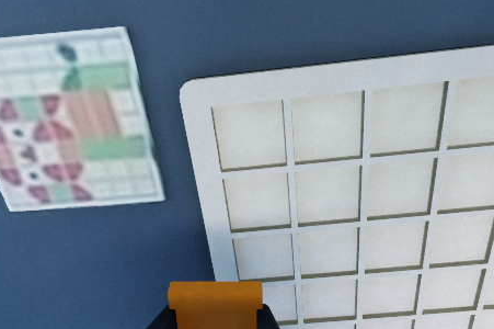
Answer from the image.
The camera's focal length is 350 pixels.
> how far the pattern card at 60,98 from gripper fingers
0.096m
